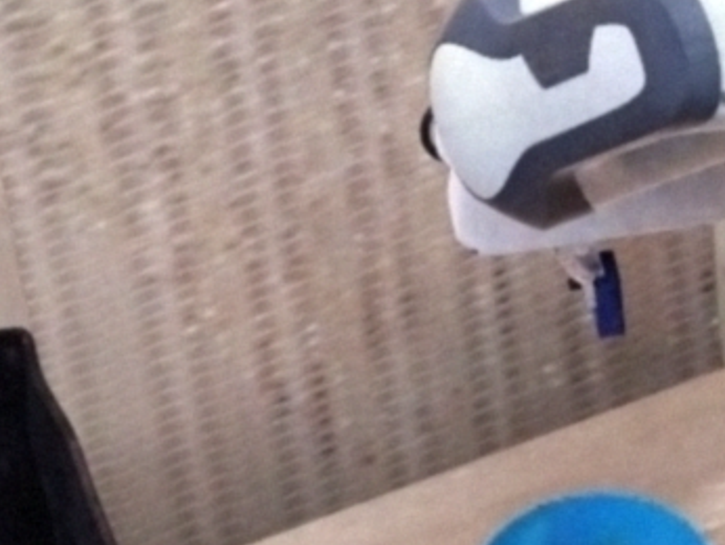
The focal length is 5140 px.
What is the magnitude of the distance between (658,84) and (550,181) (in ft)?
0.454

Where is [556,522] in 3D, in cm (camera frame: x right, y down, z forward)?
(9.4, 12.1, 248.7)

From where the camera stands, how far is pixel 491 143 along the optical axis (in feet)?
6.628

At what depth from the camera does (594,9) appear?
1.910 m

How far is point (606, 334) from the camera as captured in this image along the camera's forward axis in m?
2.295

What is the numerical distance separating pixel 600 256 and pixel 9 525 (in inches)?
12.64

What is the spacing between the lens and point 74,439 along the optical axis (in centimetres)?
228.8

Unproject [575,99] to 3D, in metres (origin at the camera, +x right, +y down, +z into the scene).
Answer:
(0.080, -0.065, 1.944)

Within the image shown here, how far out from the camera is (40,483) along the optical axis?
239.0 cm

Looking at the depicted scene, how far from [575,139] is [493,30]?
2.84 inches

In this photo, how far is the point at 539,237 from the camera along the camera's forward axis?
2.234 meters

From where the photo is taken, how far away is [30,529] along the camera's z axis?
7.904ft

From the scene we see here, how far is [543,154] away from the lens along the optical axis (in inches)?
78.33

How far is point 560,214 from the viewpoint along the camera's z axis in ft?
6.693

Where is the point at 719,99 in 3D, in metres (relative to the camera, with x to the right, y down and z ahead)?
(0.130, -0.063, 1.865)
